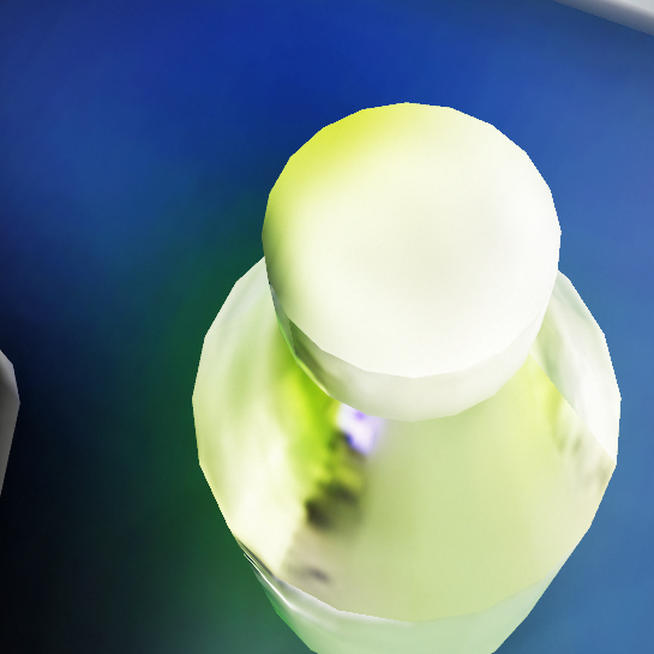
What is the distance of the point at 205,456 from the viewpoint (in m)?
0.20

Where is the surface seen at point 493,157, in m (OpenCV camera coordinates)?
(0.018, -0.019, 0.144)

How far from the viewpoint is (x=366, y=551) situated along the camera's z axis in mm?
180

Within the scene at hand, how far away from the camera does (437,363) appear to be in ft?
0.45

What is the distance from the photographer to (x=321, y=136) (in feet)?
0.48

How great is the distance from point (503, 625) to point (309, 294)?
0.11 meters

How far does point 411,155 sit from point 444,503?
49 millimetres

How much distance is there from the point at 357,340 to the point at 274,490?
0.05m

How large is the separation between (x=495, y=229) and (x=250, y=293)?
0.06m

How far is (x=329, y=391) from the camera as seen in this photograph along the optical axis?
15.2cm

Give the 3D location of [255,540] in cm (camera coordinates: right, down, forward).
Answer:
(-1.0, 3.0, 19.3)

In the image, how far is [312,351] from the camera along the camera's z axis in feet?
0.47

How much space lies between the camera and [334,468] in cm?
17.0

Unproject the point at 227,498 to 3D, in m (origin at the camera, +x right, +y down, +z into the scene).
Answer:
(-0.014, 0.024, 0.194)

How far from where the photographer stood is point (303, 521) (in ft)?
0.59

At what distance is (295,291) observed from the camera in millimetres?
140

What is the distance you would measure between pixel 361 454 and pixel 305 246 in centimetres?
3.4
